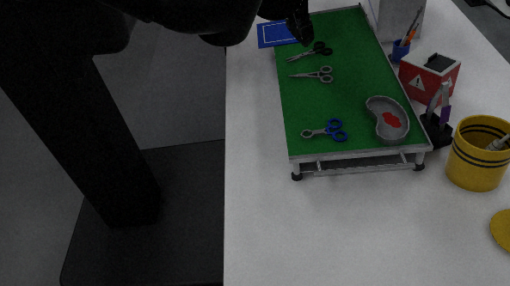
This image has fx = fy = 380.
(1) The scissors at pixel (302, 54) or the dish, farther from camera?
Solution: The scissors.
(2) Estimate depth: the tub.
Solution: About 63.2 centimeters.
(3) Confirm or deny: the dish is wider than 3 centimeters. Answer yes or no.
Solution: Yes.
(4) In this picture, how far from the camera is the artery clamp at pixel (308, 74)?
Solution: About 86.1 centimeters.
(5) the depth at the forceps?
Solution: About 69.6 centimeters.
